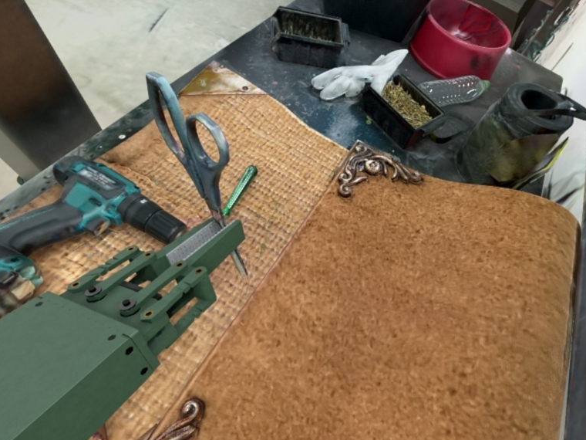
Can you tell if pixel (x=1, y=300) is closer to the camera than the clear plastic bottle located at (x=449, y=87)? Return JSON.
Answer:
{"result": true}
What is the Euclidean distance between the white glove located at (x=331, y=80) and the black cylinder located at (x=509, y=129), in mm? Return JSON.
Answer:
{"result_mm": 399}
What is the depth value of pixel (x=493, y=215), in mm? Return JSON.
Answer:
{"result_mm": 451}
Next: the white glove located at (x=331, y=80) or the teal cordless drill located at (x=85, y=190), which is closer to the camera? Return JSON.
Answer:
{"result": "teal cordless drill"}
What distance separates the black cylinder located at (x=509, y=129) from the camera, in mm? Return JSON.
Answer:
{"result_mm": 523}
Would you say pixel (x=463, y=390) is behind pixel (x=239, y=214), depth-wise, from the camera's view? Return JSON.
Answer:
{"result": false}
Now find how far pixel (x=324, y=410) is from the clear plastic bottle located at (x=449, y=87). Give it in mm. Return JSON.
Answer:
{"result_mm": 741}
distance camera pixel (x=324, y=410)
Give it in mm. Return JSON.
Answer:
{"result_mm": 360}
